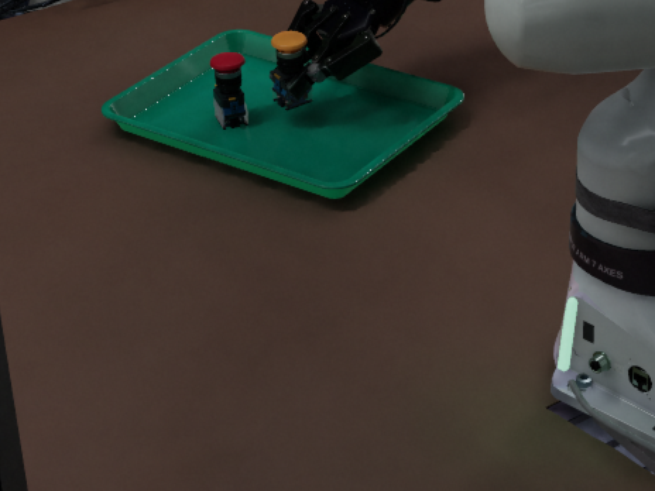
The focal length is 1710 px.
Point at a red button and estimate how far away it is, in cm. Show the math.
Location: (230, 89)
Edge pixels: (227, 52), (231, 128)
Apparent span = √((231 - 227)² + (128 - 52)²) = 76 px
Actual span ≈ 8.6 cm
Depth = focal length · actual span / apparent span = 1710 · 8.6 / 76 = 193.5 cm
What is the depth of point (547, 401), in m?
1.435
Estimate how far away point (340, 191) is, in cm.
173.3
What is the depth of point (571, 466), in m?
1.361
